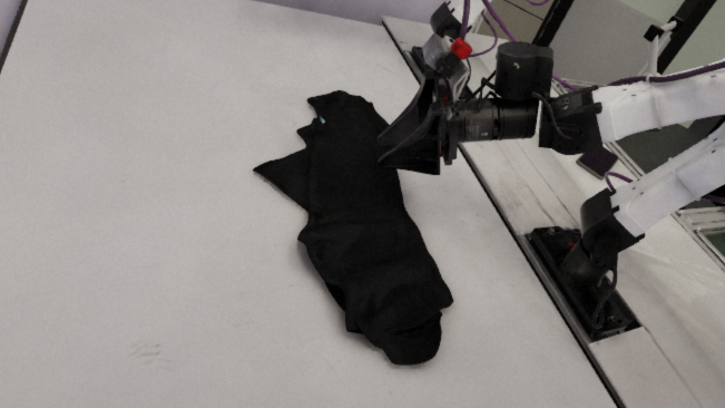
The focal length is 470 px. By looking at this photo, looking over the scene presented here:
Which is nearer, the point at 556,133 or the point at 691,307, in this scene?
the point at 556,133

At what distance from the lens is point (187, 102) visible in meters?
0.808

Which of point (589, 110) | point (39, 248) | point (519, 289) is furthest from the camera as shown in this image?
point (519, 289)

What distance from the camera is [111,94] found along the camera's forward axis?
77.5cm

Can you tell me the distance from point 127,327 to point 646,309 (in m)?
0.730

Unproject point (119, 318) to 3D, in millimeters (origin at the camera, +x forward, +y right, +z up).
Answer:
(535, -238, -113)

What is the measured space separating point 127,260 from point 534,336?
1.697 feet

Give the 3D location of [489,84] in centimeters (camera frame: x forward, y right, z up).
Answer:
(56.3, 16.3, 15.2)

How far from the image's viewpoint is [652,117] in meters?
0.503

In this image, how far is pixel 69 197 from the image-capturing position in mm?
625

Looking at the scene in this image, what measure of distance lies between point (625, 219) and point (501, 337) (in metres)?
0.235

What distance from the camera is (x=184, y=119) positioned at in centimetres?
77.5

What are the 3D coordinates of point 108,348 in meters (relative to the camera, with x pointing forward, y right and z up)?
(0.512, -0.236, -0.137)

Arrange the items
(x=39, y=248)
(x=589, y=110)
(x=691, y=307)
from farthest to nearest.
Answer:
(x=691, y=307) > (x=39, y=248) > (x=589, y=110)

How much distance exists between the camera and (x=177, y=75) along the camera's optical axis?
0.852m

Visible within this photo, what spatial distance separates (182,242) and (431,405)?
0.353m

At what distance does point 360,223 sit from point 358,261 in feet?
0.174

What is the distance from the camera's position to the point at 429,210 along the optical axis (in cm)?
77.0

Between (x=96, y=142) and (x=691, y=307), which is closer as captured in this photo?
(x=96, y=142)

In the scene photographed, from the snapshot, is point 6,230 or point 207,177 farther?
point 207,177

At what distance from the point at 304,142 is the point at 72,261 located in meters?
0.362

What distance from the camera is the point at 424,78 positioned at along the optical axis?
586 mm

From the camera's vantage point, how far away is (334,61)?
40.81 inches
